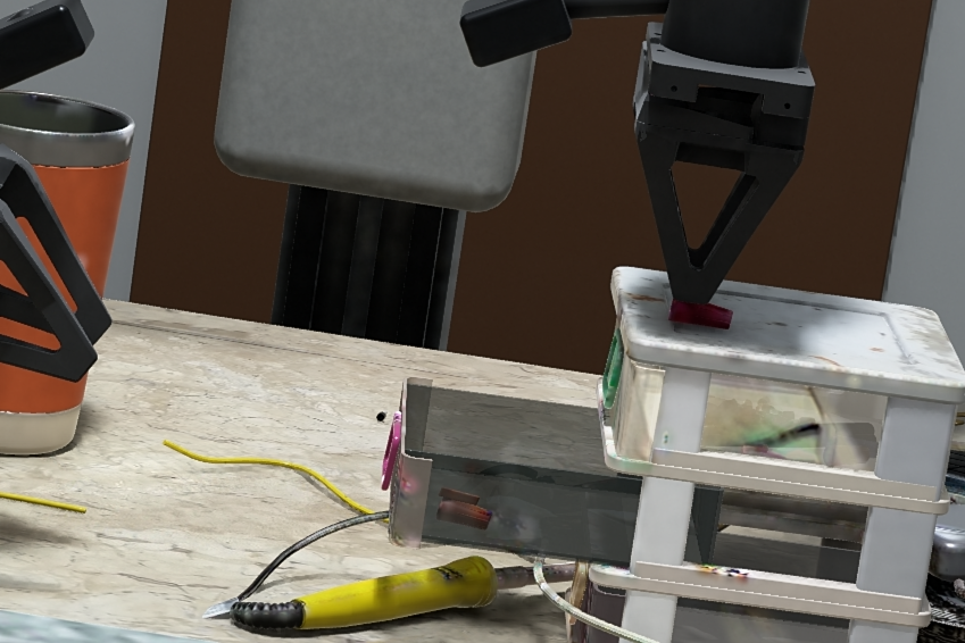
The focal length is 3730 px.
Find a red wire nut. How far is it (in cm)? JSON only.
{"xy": [704, 312], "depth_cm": 152.8}
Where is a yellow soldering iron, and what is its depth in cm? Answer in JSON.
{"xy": [377, 603], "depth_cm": 156.7}
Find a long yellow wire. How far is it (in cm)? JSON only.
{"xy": [191, 456], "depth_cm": 174.5}
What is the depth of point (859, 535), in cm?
162.6
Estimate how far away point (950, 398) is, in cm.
150.2
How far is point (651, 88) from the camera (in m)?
1.462
